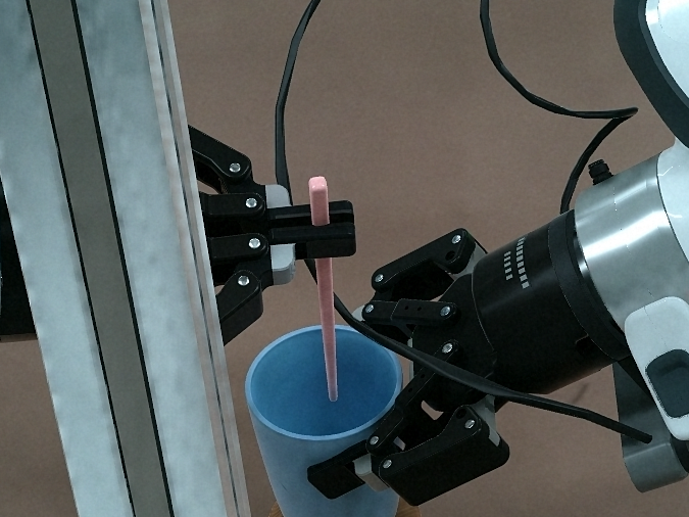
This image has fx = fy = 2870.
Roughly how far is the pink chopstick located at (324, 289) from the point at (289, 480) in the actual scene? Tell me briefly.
Close to 0.15 m.
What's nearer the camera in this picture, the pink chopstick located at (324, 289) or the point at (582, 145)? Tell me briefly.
It's the pink chopstick located at (324, 289).
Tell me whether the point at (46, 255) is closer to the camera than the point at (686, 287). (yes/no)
Yes.
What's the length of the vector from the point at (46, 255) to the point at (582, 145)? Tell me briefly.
It comes to 1.22 m.
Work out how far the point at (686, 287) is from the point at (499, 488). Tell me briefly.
~0.37 m
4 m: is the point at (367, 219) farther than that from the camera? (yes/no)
No.
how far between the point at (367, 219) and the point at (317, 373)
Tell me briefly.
I'd say 0.38 m.
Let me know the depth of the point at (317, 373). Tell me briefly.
Roughly 1.48 m from the viewpoint.
